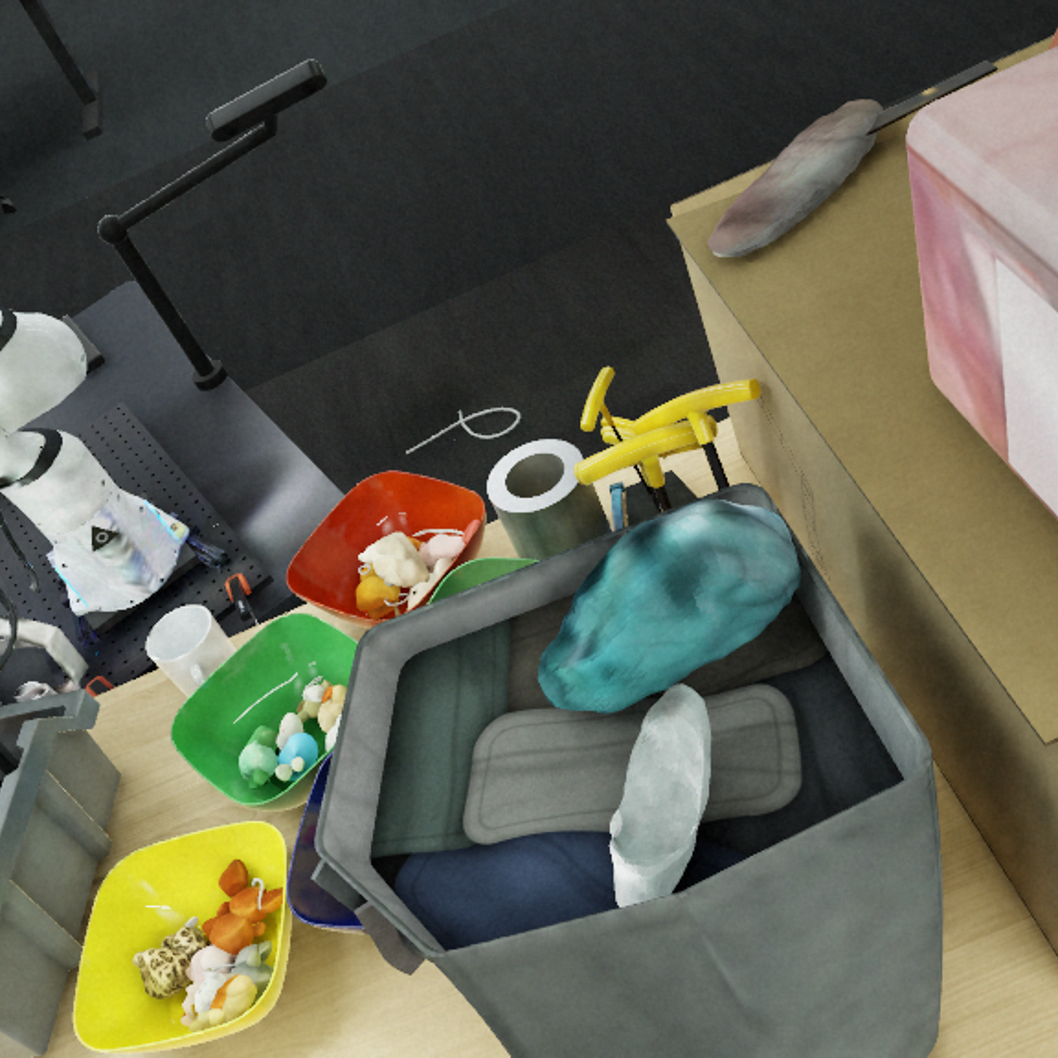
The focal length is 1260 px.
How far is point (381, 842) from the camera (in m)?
0.886
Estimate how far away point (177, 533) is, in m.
1.735
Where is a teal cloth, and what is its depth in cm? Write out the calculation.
Location: (647, 643)
Opposite edges: (538, 671), (788, 531)
Apparent size = √((788 − 538)² + (671 − 531)²) = 287 px
Actual size ≈ 19.9 cm
Distance from the camera = focal length × actual size / apparent size = 1260 × 19.9 / 287 = 87.4 cm
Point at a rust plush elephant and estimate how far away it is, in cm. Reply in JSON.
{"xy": [248, 904], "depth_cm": 114.9}
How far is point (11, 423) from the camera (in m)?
1.488
